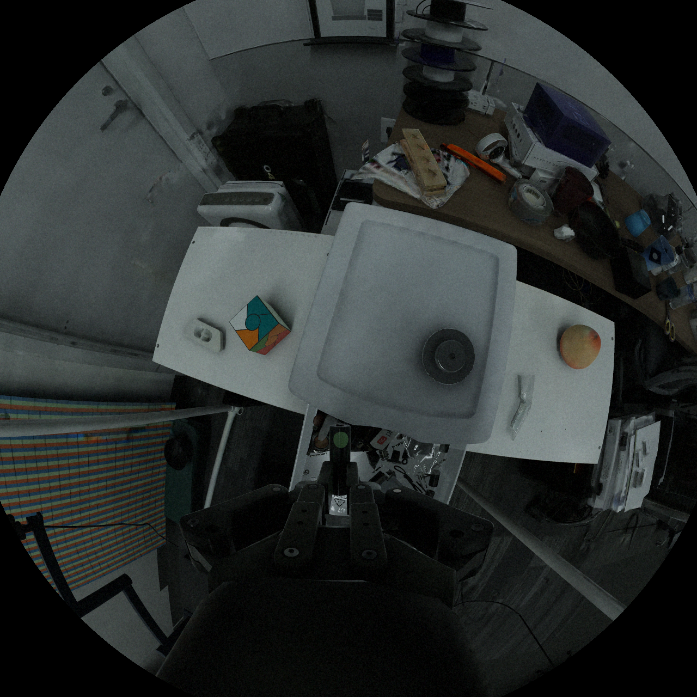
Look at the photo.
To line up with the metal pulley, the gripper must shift right.
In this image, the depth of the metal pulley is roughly 19 cm.
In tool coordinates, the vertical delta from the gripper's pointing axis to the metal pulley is 7 cm up.
